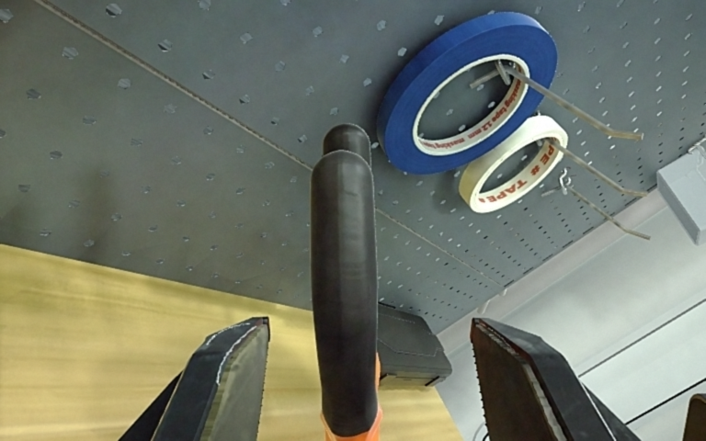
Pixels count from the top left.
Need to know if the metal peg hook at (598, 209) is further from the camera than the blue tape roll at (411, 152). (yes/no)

yes

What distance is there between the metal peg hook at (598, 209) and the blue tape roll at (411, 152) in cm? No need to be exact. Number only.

24

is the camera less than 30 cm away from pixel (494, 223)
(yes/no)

no

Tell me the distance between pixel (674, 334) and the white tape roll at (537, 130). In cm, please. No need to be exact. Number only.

58

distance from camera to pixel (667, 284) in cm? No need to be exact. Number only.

75

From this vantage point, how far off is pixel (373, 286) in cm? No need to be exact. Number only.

10

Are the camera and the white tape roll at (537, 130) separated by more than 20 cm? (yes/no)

yes

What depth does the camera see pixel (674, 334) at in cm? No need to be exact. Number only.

77

